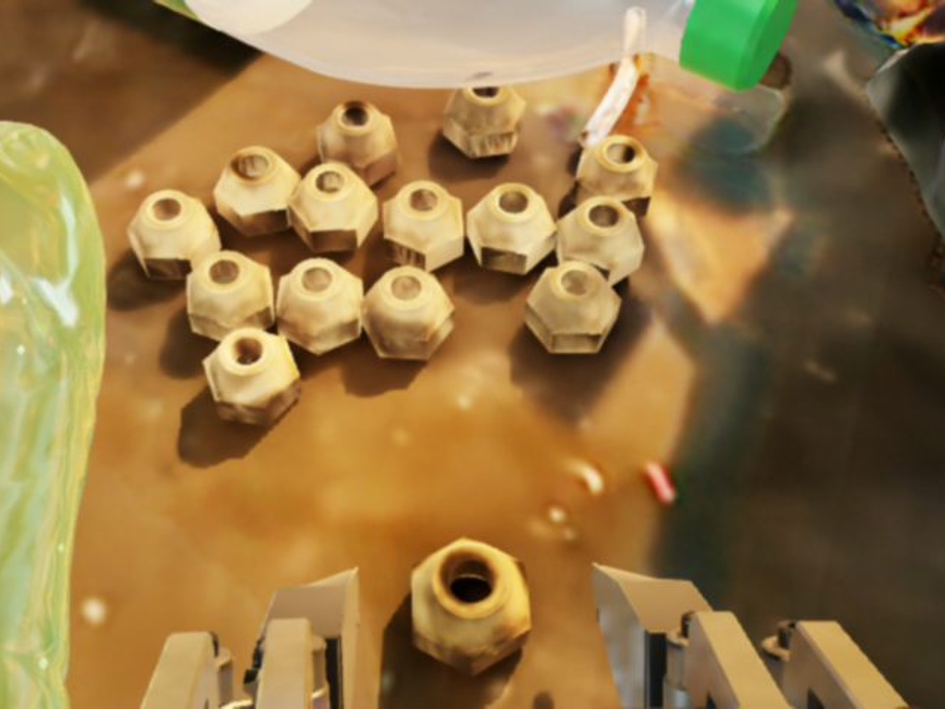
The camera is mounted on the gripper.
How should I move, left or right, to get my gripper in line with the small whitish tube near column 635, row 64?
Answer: right
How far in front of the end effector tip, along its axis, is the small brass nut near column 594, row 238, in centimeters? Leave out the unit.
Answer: 5.8
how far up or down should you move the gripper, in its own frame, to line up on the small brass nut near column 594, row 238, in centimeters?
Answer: up 6.7
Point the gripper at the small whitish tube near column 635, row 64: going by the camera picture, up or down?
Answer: up
